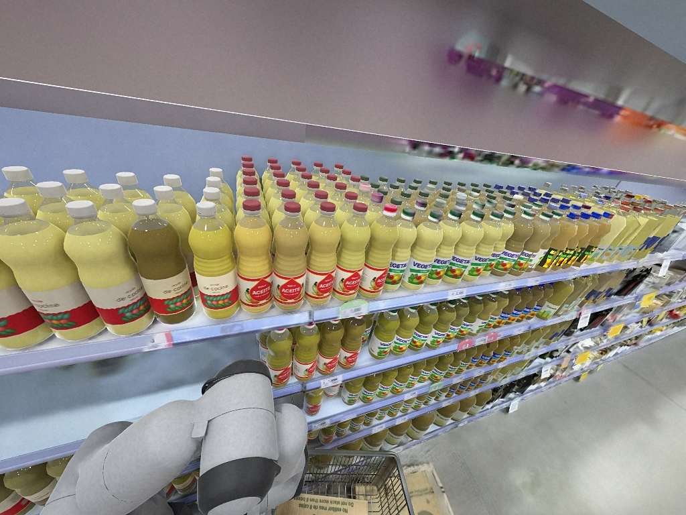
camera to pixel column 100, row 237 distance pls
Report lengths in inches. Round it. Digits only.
15
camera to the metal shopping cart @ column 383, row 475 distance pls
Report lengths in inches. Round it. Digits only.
41
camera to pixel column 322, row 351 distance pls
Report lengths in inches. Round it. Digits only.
30
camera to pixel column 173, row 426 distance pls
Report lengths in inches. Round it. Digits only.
14
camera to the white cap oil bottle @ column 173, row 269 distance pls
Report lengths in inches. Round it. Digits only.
18
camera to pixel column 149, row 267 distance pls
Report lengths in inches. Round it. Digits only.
17
